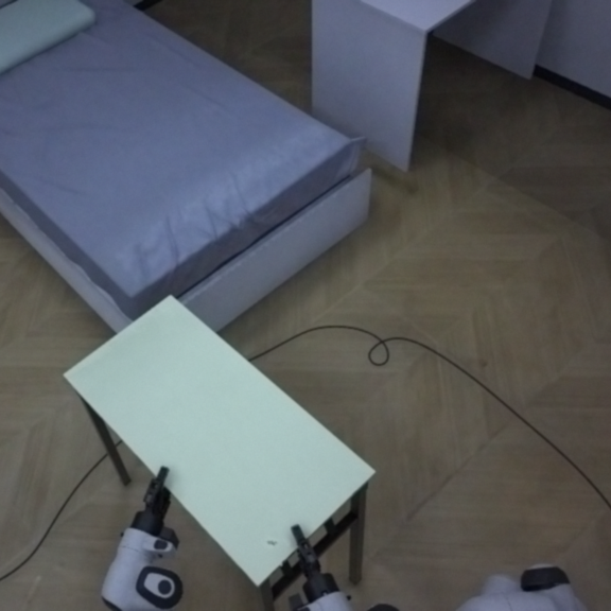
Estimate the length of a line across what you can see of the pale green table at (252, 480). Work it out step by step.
Physical size ~ 109.3 cm
Edge pixels: (104, 343), (360, 580)
Size in pixels = sqrt((360 - 104)**2 + (580 - 343)**2) = 349 px
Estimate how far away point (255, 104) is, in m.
3.151
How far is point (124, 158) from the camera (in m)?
3.030
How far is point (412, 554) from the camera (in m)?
2.398
